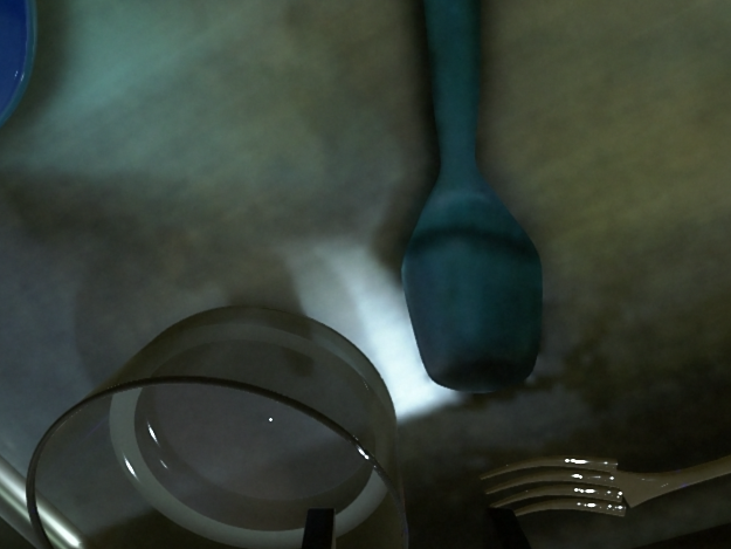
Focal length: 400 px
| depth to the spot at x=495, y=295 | 0.13 meters. |
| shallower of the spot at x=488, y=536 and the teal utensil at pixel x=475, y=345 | The spot at x=488, y=536. |
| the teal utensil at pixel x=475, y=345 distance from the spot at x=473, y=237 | 0.04 meters. |
